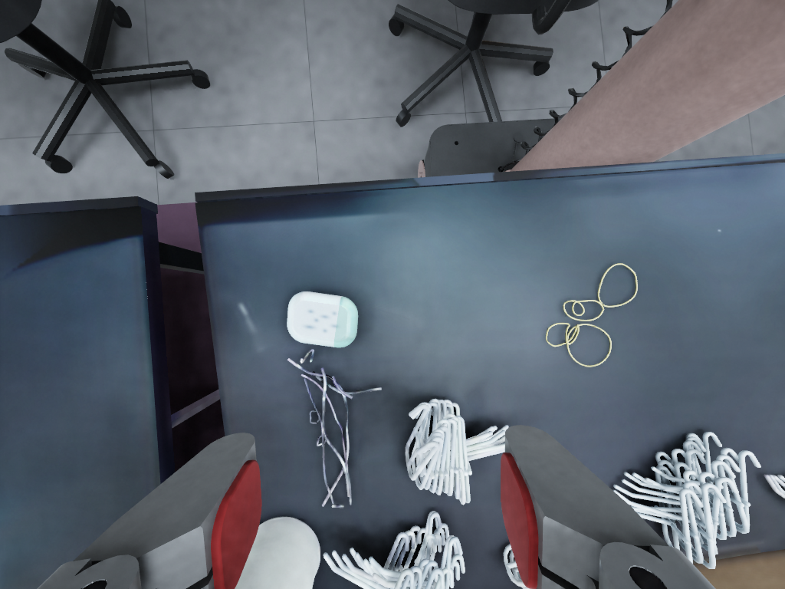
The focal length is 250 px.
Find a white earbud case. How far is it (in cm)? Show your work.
Position in the image: (313, 318)
Edge pixels: (287, 314), (357, 324)
Apparent span = √((357 − 287)² + (324 − 314)²) = 71 px
True span ≈ 6.0 cm
Distance = focal length × true span / apparent span = 250 × 6.0 / 71 = 21.1 cm
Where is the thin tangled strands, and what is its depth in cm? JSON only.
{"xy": [344, 465], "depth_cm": 21.1}
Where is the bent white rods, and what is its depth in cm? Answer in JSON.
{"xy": [707, 534], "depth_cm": 20.9}
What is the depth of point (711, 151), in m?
1.053
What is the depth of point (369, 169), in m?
0.990
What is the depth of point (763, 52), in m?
0.233
